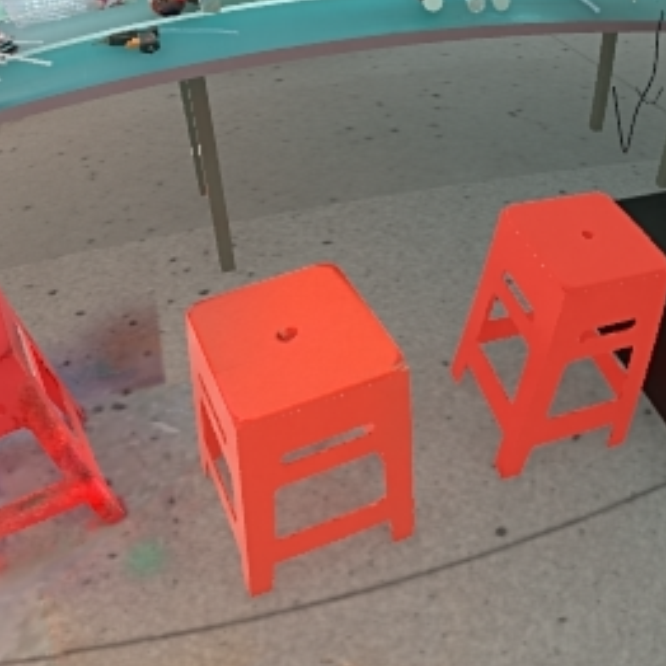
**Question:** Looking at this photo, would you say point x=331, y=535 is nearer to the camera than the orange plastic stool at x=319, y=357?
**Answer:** No.

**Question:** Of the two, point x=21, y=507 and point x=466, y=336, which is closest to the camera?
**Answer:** Point x=21, y=507.

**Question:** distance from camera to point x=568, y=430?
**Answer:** 49.3 inches.

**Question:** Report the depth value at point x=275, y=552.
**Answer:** 41.4 inches.

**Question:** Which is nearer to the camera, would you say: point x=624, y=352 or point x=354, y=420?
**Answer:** Point x=354, y=420.

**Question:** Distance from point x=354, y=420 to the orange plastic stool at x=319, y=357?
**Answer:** 4.1 inches.

